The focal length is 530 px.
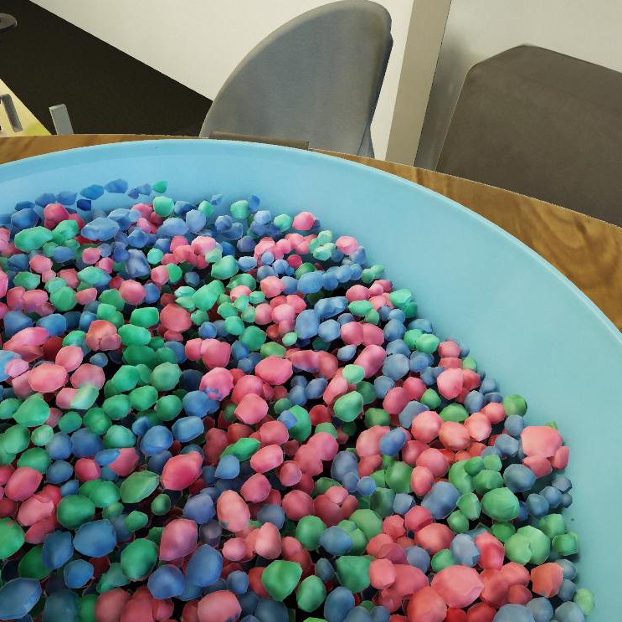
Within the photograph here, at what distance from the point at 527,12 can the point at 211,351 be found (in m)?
1.600

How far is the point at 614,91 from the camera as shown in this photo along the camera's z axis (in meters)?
1.047

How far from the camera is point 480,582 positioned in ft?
0.305

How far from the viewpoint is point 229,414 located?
0.405 feet

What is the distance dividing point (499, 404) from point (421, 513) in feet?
0.104

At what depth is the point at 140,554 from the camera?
95 mm

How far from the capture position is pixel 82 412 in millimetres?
125

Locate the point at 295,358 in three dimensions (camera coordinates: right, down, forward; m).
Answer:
(-0.004, 0.012, 0.130)

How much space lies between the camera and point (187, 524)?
9.9cm

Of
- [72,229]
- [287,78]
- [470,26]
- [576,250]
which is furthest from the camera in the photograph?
[470,26]

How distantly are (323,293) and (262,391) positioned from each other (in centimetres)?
3.5

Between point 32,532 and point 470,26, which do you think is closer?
point 32,532

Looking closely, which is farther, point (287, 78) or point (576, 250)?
point (287, 78)

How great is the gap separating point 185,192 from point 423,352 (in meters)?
0.077

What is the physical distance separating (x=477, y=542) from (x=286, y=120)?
3.902 ft

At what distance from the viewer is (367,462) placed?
12.1 centimetres

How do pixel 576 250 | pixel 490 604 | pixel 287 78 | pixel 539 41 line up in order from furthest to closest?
pixel 539 41, pixel 287 78, pixel 576 250, pixel 490 604

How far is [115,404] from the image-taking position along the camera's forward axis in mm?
115

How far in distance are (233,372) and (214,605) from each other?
0.171ft

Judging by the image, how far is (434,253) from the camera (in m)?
0.134

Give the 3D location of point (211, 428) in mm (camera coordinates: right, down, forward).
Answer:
(-24, 28, 126)

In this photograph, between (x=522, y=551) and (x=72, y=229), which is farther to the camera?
(x=72, y=229)

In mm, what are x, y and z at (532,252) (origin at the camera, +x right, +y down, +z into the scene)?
(50, -13, 119)
